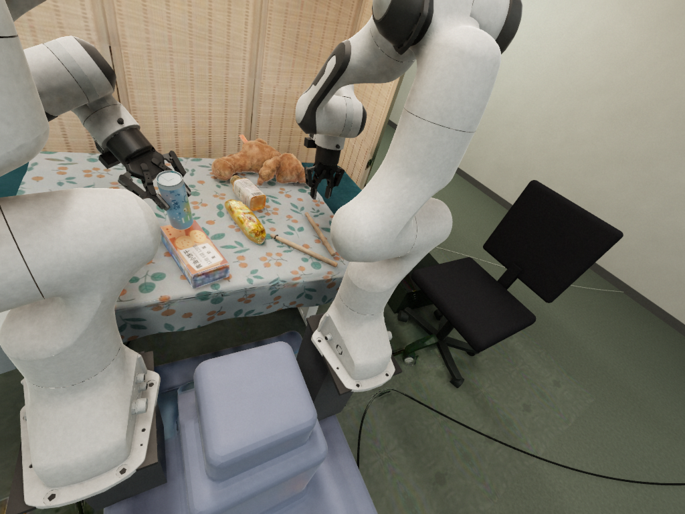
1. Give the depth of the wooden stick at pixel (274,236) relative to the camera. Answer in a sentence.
The wooden stick at pixel (274,236) has a depth from the camera of 956 mm.
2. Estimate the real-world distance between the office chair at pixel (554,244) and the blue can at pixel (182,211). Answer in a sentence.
The vector from the office chair at pixel (554,244) to the blue can at pixel (182,211) has a length of 1537 mm.
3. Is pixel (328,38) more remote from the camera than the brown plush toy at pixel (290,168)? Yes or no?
yes
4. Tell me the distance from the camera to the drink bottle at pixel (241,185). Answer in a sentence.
The drink bottle at pixel (241,185) sits 1042 mm from the camera.
